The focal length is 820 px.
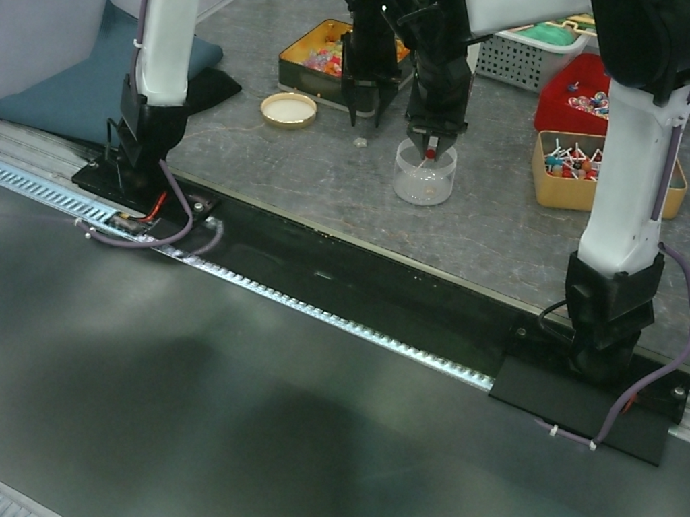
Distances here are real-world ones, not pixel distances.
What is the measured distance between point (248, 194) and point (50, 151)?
296mm

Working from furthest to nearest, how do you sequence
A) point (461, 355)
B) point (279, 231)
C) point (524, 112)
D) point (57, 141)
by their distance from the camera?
point (524, 112)
point (57, 141)
point (279, 231)
point (461, 355)

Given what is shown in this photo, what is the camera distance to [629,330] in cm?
83.6

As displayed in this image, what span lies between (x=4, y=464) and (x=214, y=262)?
0.338 m

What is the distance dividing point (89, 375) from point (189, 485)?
17.7 centimetres

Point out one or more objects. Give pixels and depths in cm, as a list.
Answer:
- black cloth (205, 87): 127.4 cm
- grey laundry basket (549, 64): 128.0 cm

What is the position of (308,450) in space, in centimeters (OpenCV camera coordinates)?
(-3.5, 18.9, 80.3)

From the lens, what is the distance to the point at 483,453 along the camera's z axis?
81.2 cm

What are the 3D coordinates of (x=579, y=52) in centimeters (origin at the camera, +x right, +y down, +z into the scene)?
(40.3, -35.5, 140.4)

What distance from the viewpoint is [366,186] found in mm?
1135

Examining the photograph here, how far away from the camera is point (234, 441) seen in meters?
0.806

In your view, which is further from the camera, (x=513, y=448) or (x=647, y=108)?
(x=513, y=448)

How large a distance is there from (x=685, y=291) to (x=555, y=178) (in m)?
0.218

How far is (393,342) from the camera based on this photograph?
919 millimetres

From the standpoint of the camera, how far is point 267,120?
1235mm

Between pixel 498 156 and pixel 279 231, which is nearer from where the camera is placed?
pixel 279 231

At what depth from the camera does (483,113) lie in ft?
4.248

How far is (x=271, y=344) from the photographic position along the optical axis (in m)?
0.904
